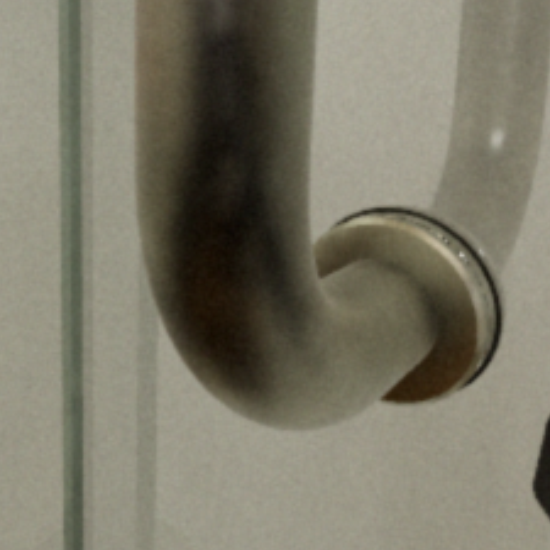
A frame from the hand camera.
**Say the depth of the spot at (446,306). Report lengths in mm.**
114

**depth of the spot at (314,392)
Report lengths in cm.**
8.2

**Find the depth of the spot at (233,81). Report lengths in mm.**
60

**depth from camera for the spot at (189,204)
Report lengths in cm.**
6.4

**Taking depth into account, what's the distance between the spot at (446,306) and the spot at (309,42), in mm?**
61

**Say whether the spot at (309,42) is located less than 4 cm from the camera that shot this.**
Nope.

